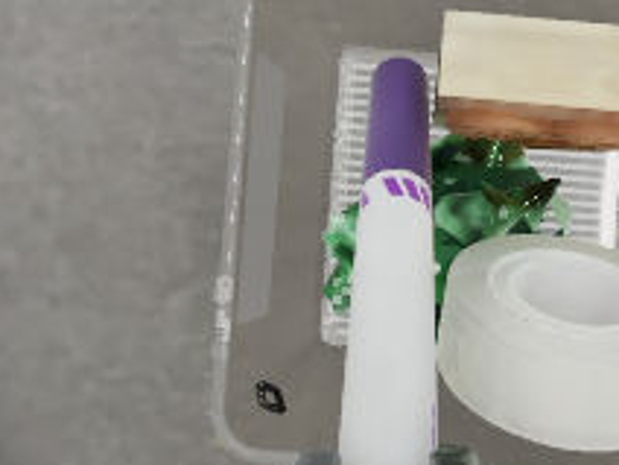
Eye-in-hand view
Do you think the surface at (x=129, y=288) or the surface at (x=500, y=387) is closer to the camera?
the surface at (x=500, y=387)
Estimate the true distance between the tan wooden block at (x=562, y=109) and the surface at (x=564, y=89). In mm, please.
approx. 5 mm
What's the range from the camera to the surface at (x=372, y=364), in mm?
approx. 123 mm
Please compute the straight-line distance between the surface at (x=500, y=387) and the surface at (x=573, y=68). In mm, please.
approx. 66 mm
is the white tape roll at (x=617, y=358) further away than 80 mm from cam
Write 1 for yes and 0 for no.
1
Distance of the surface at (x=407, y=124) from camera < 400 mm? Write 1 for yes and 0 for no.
1
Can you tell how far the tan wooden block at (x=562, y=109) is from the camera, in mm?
approx. 168 mm
